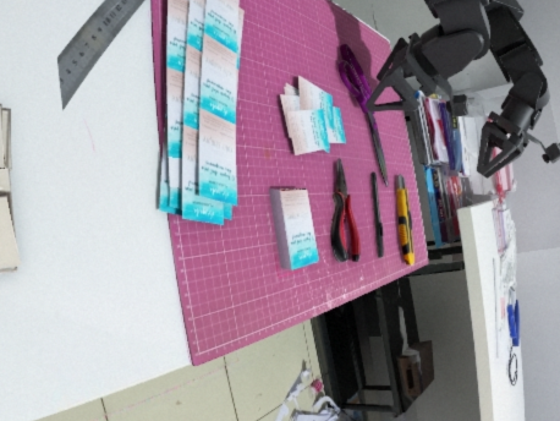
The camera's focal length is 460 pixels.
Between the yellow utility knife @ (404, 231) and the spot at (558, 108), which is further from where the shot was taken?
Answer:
spot at (558, 108)
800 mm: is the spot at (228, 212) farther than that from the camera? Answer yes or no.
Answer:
No.
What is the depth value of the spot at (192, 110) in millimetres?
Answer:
389
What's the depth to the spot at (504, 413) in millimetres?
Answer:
1277
